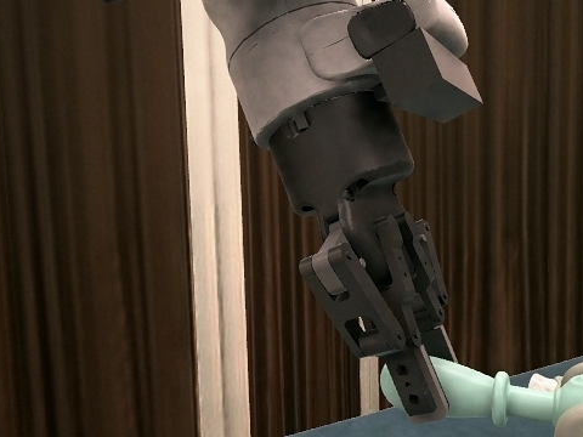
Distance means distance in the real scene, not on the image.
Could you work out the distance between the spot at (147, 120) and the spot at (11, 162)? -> ~7.1 inches
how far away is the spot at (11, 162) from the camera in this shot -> Roughly 24.3 inches.
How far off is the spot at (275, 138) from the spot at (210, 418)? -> About 19.2 inches apart.
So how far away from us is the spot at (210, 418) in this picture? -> The depth is 24.8 inches.
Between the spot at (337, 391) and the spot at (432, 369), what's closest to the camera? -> The spot at (432, 369) is closer to the camera.
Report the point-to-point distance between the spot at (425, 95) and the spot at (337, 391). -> 33.4 inches or so.
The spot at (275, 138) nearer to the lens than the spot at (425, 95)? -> no
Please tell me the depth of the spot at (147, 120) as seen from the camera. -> Somewhere near 23.7 inches.
